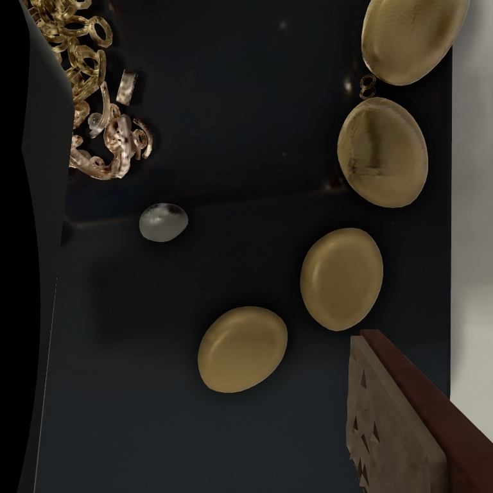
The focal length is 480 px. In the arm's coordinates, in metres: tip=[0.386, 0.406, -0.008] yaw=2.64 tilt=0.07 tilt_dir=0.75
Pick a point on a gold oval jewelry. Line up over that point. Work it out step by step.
Gold oval jewelry: pixel (391, 33)
Spot straight below the gripper: (180, 312)
Error right in the image ≈ 0.050 m
Error up in the image ≈ 0.069 m
Image right, in the arm's axes = (cos(yaw), sin(yaw)) = (cos(2.64), sin(2.64)) = (-0.877, 0.481)
Image up, in the arm's axes = (-sin(yaw), cos(yaw)) = (-0.481, -0.877)
Move = error right * image right + error up * image up = 0.050 * (-0.877, 0.481) + 0.069 * (-0.481, -0.877) = (-0.077, -0.036) m
Goal = tip + move = (0.386, 0.406) + (-0.077, -0.036) = (0.309, 0.370) m
Distance to move = sqrt((-0.077)^2 + (-0.036)^2) = 0.085 m
Already lined up (within 0.02 m)? 0.085 >= 0.02, so no
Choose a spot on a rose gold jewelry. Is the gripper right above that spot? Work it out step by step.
Rose gold jewelry: pixel (115, 146)
Spot straight below the gripper: (180, 312)
Error right in the image ≈ -0.014 m
Error up in the image ≈ 0.044 m
Image right, in the arm's axes = (cos(yaw), sin(yaw)) = (cos(2.64), sin(2.64)) = (-0.877, 0.481)
Image up, in the arm's axes = (-sin(yaw), cos(yaw)) = (-0.481, -0.877)
Move = error right * image right + error up * image up = -0.014 * (-0.877, 0.481) + 0.044 * (-0.481, -0.877) = (-0.009, -0.045) m
Goal = tip + move = (0.386, 0.406) + (-0.009, -0.045) = (0.377, 0.361) m
Distance to move = sqrt((-0.009)^2 + (-0.045)^2) = 0.046 m
Lined up (within 0.02 m)? 0.046 >= 0.02, so no
